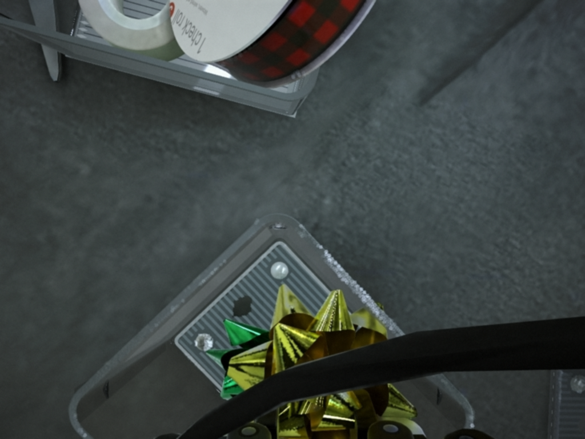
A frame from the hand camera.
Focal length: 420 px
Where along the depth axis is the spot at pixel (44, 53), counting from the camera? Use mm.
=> Its depth is about 197 millimeters.
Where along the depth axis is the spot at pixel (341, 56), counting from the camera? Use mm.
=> Its depth is about 208 millimeters.
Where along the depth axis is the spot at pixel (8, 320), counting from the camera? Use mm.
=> Its depth is about 210 millimeters.
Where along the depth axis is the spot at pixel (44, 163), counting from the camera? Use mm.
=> Its depth is about 207 millimeters.
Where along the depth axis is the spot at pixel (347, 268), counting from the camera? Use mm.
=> Its depth is about 211 millimeters.
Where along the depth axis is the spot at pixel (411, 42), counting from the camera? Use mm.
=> Its depth is about 208 millimeters.
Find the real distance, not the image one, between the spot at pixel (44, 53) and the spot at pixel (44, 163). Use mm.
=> Best guess: 52 millimeters.
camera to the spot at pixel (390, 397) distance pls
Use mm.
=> Around 130 millimeters.
